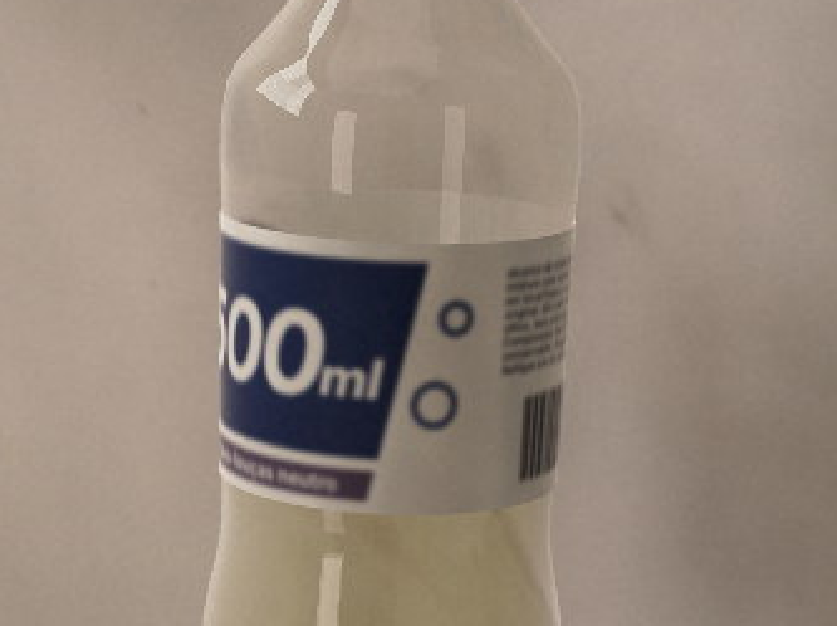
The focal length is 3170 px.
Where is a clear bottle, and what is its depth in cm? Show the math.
Pixel: (328, 345)
Opposite edges: (219, 386), (562, 398)
Span in the image = √((562 - 219)² + (398 - 386)²) = 343 px
Real span ≈ 5.6 cm
Distance = focal length × real span / span in the image = 3170 × 5.6 / 343 = 51.8 cm
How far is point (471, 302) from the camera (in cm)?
49.5
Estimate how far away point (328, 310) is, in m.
0.50
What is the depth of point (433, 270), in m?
0.49
